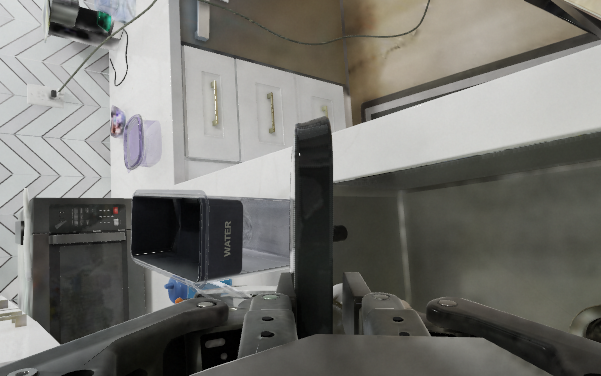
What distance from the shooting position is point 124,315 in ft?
4.221

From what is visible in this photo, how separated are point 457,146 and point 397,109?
124.6 cm

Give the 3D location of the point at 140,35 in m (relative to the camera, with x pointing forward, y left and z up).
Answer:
(1.497, 0.582, 0.555)

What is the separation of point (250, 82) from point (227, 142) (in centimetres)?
25.5

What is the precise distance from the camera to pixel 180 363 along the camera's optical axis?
117mm

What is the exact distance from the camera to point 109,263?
1.285m

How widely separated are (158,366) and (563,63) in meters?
0.496

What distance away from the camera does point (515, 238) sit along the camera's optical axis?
0.699 metres

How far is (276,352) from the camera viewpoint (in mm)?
33

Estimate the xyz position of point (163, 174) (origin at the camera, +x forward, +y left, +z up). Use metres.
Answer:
(1.299, 0.434, 0.043)

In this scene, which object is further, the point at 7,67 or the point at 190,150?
the point at 7,67

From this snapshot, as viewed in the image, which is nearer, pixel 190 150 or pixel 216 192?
pixel 216 192

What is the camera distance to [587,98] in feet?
1.374

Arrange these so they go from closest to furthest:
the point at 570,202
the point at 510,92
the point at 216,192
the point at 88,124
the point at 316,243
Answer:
the point at 316,243
the point at 510,92
the point at 570,202
the point at 216,192
the point at 88,124

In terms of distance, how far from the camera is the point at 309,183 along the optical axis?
13.3cm

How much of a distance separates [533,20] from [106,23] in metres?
1.549

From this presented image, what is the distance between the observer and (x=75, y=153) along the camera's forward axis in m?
1.679
